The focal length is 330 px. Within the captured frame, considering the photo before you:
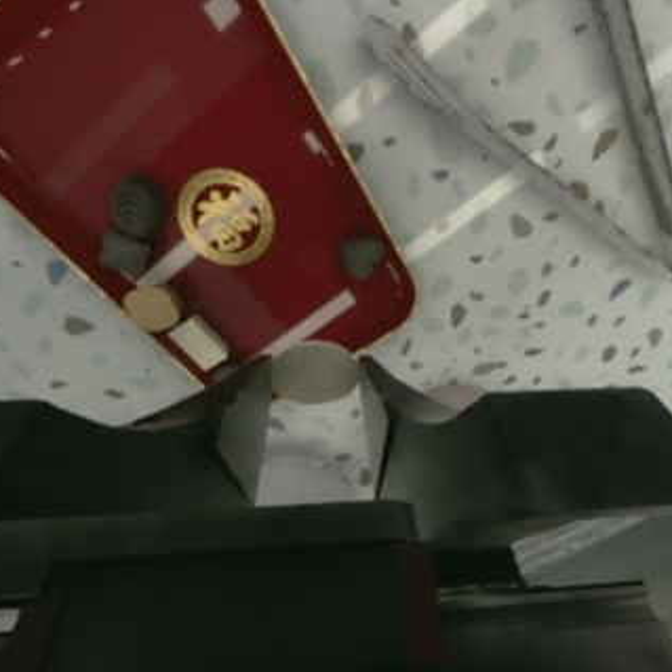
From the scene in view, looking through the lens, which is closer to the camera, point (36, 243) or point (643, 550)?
point (36, 243)

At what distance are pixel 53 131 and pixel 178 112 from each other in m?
0.07

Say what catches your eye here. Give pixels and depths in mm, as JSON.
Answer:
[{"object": "tan chocolate", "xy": [159, 298], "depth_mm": 211}, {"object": "white oval chocolate", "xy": [323, 367], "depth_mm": 145}, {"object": "red tray", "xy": [36, 97], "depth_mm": 182}, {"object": "cream chocolate", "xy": [186, 336], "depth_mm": 234}, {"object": "dark brown chocolate", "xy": [135, 218], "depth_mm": 194}]

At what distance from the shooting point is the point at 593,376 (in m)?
0.28

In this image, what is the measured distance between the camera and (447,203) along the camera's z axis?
213mm

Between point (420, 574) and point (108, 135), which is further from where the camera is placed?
point (108, 135)

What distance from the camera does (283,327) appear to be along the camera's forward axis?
245mm

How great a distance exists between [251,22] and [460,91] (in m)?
0.12

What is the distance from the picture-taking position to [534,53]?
178mm

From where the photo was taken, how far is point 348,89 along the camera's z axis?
185mm

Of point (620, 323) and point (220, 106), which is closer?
point (220, 106)

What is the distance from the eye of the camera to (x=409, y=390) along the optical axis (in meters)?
0.10

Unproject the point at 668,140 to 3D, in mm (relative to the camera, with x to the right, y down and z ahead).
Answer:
(215, -126, 198)

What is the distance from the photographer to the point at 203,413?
0.265 feet

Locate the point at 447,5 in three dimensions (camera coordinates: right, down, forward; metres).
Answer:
(0.060, -0.172, 0.169)

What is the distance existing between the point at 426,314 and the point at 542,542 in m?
0.35

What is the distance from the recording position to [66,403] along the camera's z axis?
0.896 ft
